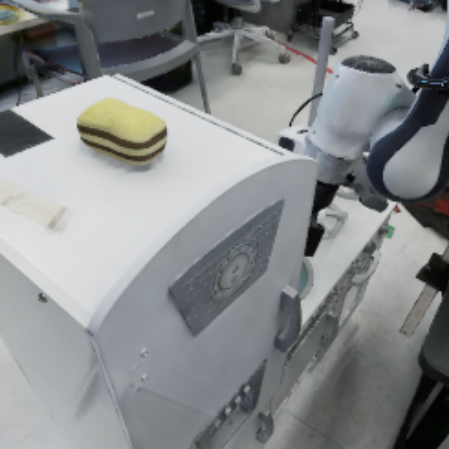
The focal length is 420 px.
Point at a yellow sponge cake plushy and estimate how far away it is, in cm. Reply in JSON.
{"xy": [132, 132], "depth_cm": 37.3}
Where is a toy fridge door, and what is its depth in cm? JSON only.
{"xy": [180, 415], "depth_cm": 42.3}
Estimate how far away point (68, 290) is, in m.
0.29
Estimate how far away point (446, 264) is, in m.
0.54
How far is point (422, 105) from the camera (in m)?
0.46
